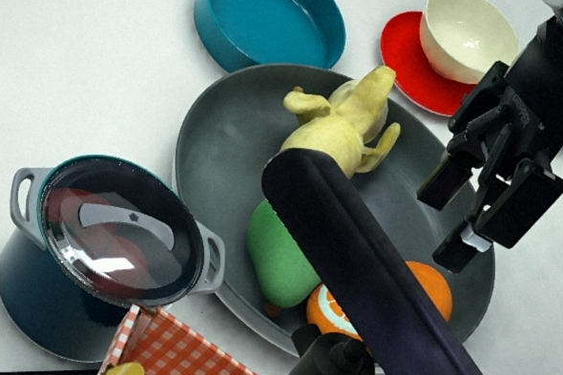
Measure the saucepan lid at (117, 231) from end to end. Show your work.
Actual size: about 11.3 cm
Edges: (49, 181), (193, 288)
Apparent size = sqrt((193 - 49)^2 + (288 - 181)^2) = 179 px
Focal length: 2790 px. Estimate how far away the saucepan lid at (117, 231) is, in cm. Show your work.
Depth = focal length * actual size / apparent size = 2790 * 11.3 / 179 = 176.1 cm
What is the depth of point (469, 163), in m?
1.866
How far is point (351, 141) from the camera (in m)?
1.931
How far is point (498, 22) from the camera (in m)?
2.107
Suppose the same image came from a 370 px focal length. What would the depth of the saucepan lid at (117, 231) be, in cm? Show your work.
Depth = focal length * actual size / apparent size = 370 * 11.3 / 179 = 23.4 cm
